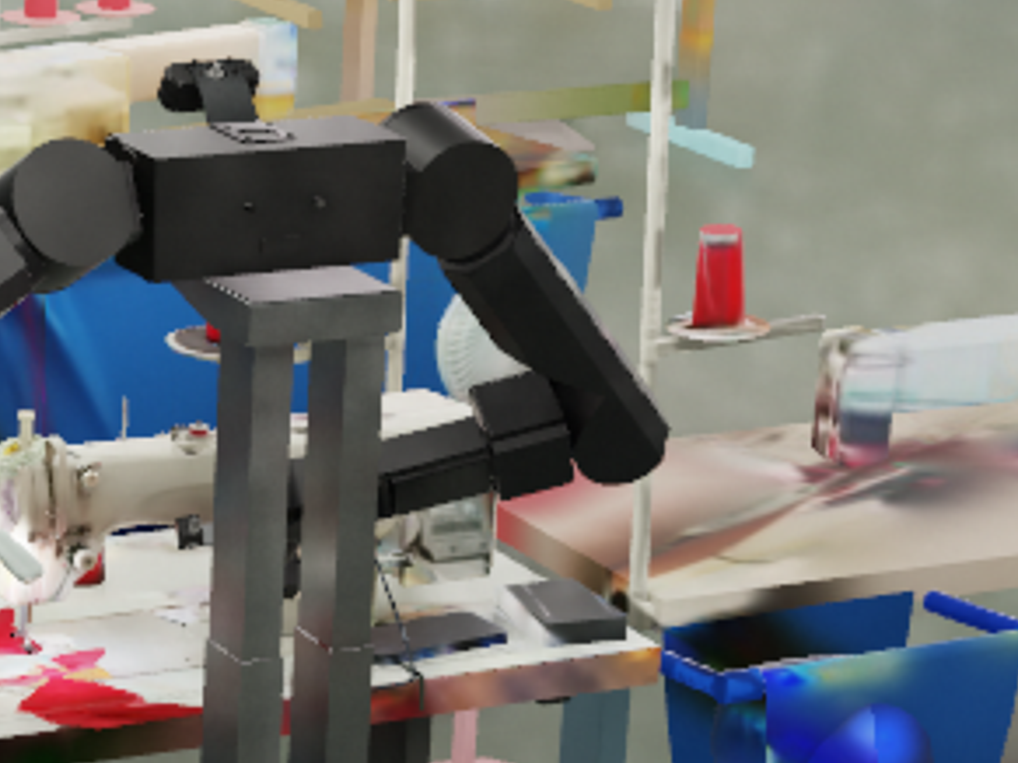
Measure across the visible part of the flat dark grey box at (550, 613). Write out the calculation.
Real size ≈ 11.7 cm
Endpoints: (504, 618), (615, 607)
Apparent size = sqrt((615 - 504)^2 + (618 - 607)^2) = 112 px
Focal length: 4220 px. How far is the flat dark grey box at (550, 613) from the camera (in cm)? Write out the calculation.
Distance = focal length * real size / apparent size = 4220 * 11.7 / 112 = 440.8 cm
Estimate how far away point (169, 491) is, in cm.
432.3
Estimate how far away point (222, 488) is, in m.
3.91
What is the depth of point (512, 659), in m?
4.38
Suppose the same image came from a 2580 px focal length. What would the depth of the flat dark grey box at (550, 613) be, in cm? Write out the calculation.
Distance = focal length * real size / apparent size = 2580 * 11.7 / 112 = 269.5 cm
